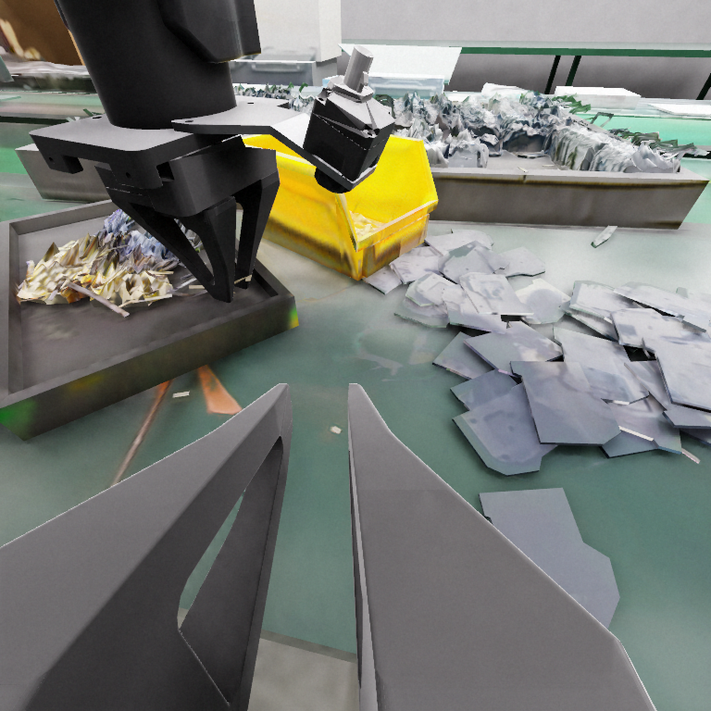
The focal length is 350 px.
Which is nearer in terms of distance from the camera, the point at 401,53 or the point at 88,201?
the point at 88,201

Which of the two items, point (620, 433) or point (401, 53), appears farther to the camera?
point (401, 53)

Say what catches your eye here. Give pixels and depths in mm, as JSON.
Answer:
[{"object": "grey plate", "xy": [606, 380], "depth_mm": 188}, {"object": "large dark grey tray", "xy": [593, 204], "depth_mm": 320}]

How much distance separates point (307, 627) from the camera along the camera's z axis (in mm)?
117

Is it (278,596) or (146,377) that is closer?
(278,596)

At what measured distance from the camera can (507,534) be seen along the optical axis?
0.450ft

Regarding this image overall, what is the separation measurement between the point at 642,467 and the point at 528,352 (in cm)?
7.7

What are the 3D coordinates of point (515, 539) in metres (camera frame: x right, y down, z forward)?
(0.062, 0.072, 0.136)

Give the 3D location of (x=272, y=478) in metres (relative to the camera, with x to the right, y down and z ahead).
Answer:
(-0.020, 0.030, 0.084)

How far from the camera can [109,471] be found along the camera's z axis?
0.158m

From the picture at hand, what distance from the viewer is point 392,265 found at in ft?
0.898

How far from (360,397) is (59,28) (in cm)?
167.0

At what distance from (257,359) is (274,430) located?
0.137 metres

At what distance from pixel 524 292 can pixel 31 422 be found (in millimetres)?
303

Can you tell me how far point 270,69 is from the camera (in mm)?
1270

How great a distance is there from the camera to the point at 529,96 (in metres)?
0.568

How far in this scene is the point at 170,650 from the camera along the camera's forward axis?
4.0cm

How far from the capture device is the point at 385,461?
53mm
